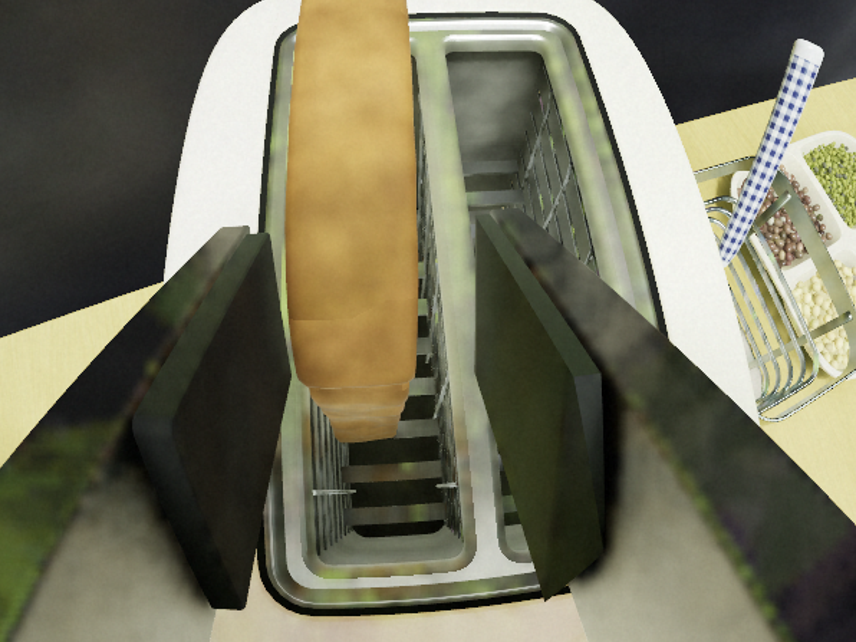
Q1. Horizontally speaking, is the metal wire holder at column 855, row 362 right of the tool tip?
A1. Yes.

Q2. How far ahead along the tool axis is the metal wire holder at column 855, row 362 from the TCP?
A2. About 0.059 metres.

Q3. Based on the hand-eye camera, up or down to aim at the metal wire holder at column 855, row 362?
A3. Down.

